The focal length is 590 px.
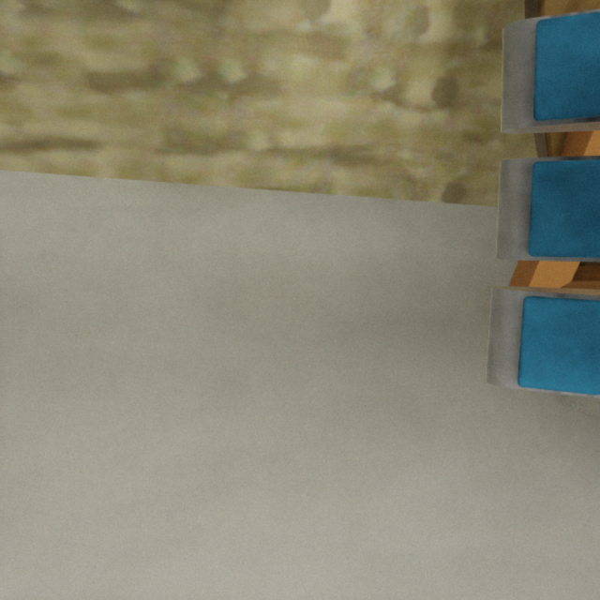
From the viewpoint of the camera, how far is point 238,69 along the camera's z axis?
112.1 centimetres

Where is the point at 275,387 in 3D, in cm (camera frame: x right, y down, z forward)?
(-3.3, 11.5, 77.5)

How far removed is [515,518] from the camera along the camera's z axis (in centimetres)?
64.1

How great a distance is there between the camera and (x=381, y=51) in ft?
3.681

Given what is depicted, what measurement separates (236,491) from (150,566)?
0.117 m

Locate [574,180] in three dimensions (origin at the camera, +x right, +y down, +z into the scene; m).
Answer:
(0.062, -0.027, 0.135)

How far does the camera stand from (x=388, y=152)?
4.100ft

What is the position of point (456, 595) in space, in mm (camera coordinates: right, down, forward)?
(147, 278, 557)

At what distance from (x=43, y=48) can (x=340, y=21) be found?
540mm

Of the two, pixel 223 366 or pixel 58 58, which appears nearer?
pixel 223 366

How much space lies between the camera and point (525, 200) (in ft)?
0.463

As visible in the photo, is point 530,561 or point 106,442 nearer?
point 530,561

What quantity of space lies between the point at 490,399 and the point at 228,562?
1.394 ft

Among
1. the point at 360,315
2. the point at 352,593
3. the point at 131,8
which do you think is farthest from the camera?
the point at 131,8

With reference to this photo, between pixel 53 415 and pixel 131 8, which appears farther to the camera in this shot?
pixel 131 8

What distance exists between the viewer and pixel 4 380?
0.728m

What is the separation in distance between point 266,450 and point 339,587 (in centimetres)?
17.8

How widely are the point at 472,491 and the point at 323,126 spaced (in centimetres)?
79.5

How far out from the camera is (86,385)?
2.418 feet

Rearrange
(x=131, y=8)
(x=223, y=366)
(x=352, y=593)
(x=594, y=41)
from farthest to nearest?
(x=131, y=8) → (x=223, y=366) → (x=352, y=593) → (x=594, y=41)

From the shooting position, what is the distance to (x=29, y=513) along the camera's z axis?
22.73 inches

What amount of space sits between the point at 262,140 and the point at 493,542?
2.872 ft

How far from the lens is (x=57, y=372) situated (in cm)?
75.1
